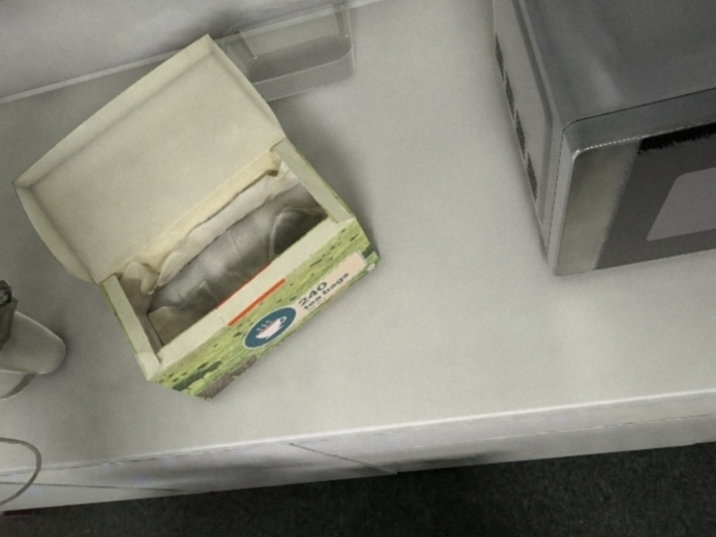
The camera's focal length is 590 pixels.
Question: Report the depth value at the box at [187, 196]. Answer in mm. Reply in plain English.
Answer: Maybe 612 mm.

Question: How far does the camera sit from the clear plastic tray at [265, 52], in mm? Reply in plain English.
Answer: The camera is 822 mm from the clear plastic tray at [265, 52].

Question: Let me know whether the mug at [36, 353] is farther from the camera than 300 mm.
Answer: Yes

